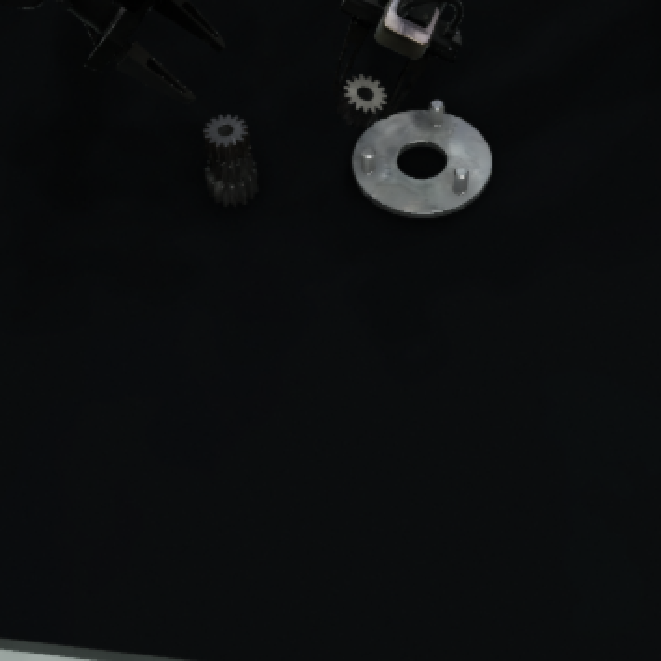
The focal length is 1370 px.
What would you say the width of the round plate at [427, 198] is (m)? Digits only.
0.14
